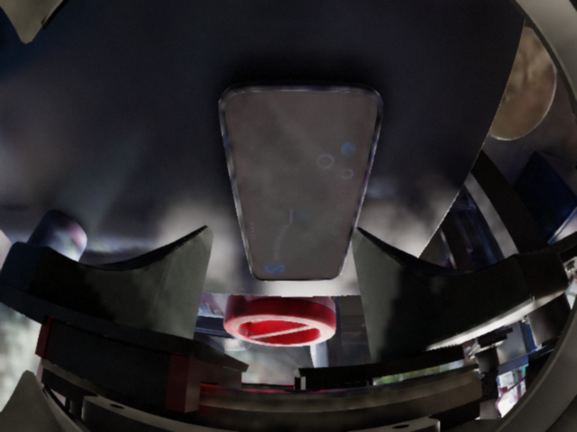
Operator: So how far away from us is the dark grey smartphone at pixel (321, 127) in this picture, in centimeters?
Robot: 11.5 cm
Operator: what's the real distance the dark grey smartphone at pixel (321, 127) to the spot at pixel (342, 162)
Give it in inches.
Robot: 0.9 in
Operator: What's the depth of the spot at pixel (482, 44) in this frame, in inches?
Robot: 3.2 in
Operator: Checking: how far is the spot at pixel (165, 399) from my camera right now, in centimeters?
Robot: 2.3 cm
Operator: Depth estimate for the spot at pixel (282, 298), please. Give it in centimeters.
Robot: 30.2 cm
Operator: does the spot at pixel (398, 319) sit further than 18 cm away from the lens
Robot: no
